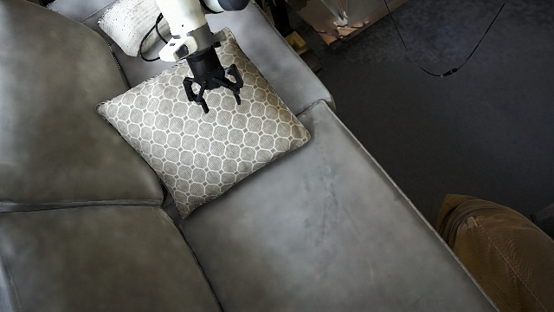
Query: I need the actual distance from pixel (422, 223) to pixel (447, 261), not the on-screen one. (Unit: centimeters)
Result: 10.5
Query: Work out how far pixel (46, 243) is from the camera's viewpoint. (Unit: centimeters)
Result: 64.5
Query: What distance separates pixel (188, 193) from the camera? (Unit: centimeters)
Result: 97.5
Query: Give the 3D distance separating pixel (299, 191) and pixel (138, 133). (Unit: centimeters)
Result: 52.2
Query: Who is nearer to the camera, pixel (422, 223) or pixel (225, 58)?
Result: pixel (422, 223)
